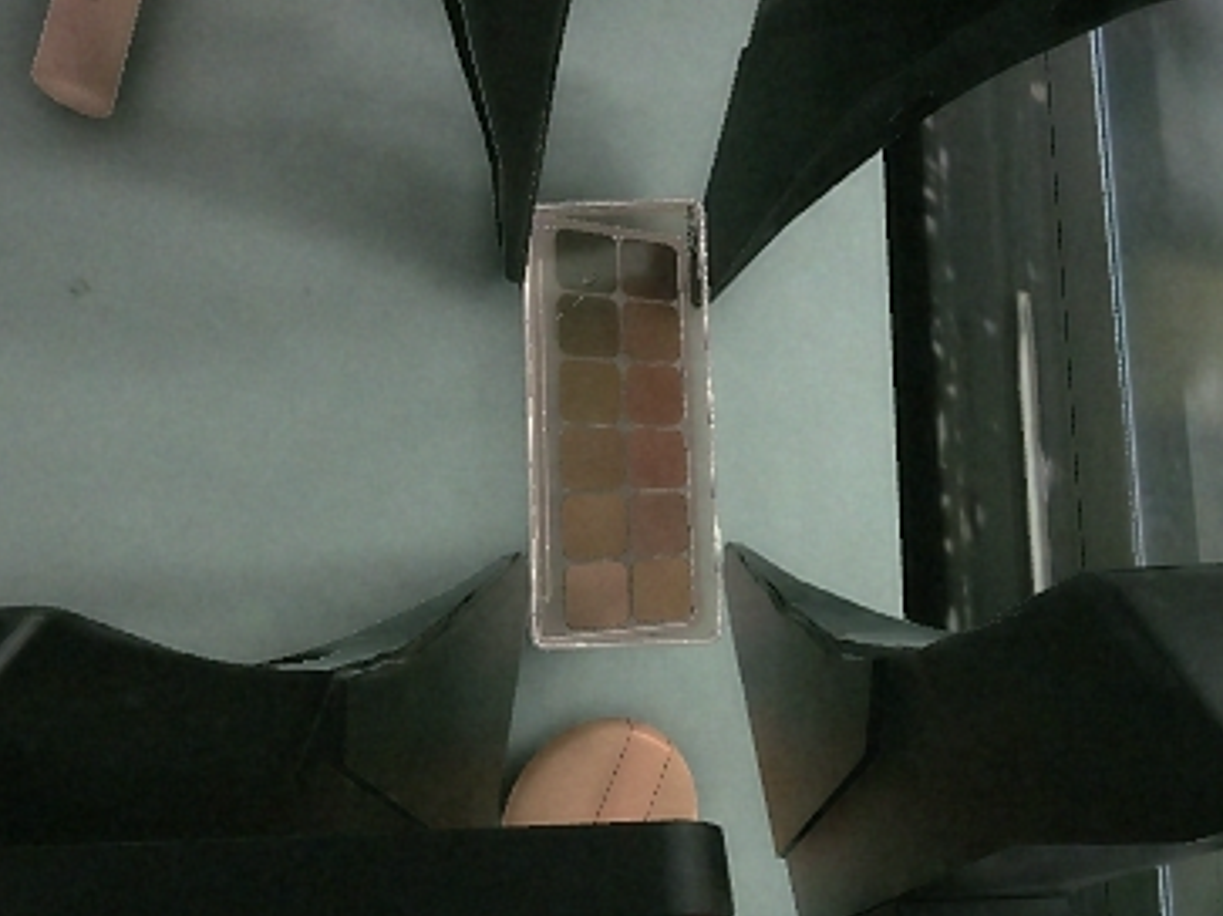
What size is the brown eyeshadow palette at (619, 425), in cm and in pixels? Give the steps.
Real span ≈ 12.5 cm
Edges: (612, 199), (627, 645)
Span in pixels = √((627 - 612)² + (645 - 199)²) = 446 px
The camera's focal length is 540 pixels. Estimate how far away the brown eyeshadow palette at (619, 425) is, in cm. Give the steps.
Distance from the camera = focal length · real span / span in pixels = 540 · 12.5 / 446 = 15.1 cm
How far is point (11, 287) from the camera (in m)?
0.123
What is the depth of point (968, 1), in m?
0.088
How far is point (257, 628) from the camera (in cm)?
13.5
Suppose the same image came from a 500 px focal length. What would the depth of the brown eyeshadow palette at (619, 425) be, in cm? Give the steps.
Distance from the camera = focal length · real span / span in pixels = 500 · 12.5 / 446 = 14.0 cm
